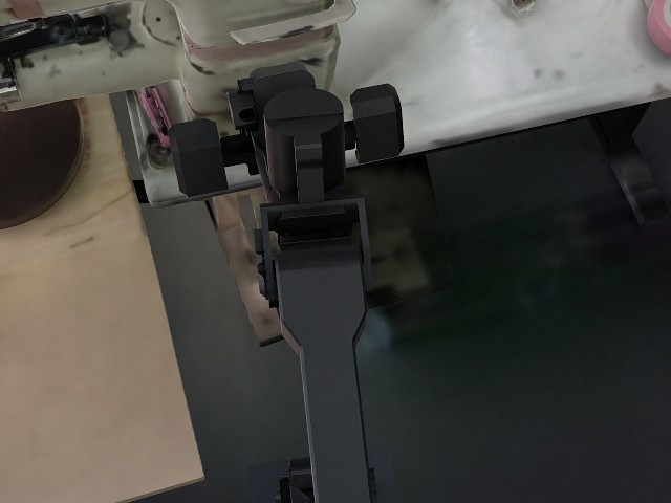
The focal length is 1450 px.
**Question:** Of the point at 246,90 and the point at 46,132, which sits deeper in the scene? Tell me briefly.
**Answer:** the point at 46,132

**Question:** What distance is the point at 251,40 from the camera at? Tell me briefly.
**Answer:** I'd estimate 1.291 m.

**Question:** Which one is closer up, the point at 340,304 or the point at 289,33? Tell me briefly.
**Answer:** It looks like the point at 340,304 is nearer.

